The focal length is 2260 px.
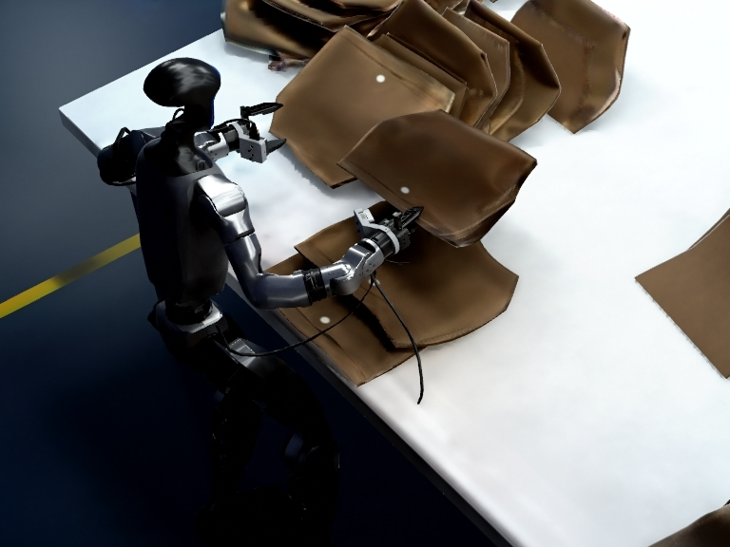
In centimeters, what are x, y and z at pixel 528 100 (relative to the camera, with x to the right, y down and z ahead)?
(34.6, -36.6, 477.3)

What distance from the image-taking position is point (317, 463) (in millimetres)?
4667

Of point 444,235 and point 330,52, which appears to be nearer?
point 444,235

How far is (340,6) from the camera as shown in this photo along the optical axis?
5.003m

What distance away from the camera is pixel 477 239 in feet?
13.986

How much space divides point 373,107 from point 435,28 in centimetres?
22.8

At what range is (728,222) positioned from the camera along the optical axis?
4348 mm

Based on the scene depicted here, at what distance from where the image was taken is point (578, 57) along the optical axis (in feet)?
15.828

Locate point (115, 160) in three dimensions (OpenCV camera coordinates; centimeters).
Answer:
(-49.7, -22.4, 450.8)

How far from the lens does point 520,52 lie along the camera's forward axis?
188.35 inches

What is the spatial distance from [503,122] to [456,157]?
36.3 cm

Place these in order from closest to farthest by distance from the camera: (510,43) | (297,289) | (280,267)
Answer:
(297,289), (280,267), (510,43)

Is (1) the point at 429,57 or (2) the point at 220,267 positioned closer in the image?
(2) the point at 220,267

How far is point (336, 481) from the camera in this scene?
15.480 feet

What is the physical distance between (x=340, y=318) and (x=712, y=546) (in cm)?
96.6

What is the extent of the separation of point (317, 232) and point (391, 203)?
22.9 cm

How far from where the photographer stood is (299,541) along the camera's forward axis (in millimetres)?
4798

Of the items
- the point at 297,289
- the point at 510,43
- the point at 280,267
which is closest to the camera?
the point at 297,289

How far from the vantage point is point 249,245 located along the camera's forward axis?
4.199 m

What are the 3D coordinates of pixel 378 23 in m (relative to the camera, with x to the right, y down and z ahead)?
(0.031, -0.567, 5.121)

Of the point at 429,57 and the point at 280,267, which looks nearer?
the point at 280,267

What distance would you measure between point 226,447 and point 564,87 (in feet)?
3.483

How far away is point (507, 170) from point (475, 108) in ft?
1.276
